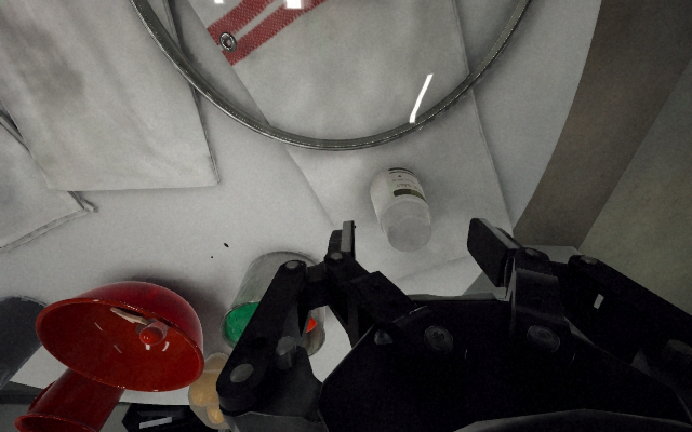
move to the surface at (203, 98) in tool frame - Left: 14.7 centimetres, up: 7.4 centimetres and forward: 7.0 centimetres
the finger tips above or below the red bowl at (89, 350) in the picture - Above
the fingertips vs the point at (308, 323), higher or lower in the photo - Higher
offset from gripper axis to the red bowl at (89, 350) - Left: 33.6 centimetres and down: 19.3 centimetres
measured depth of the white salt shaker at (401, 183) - 20.0 centimetres
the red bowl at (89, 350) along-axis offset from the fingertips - 6.8 centimetres
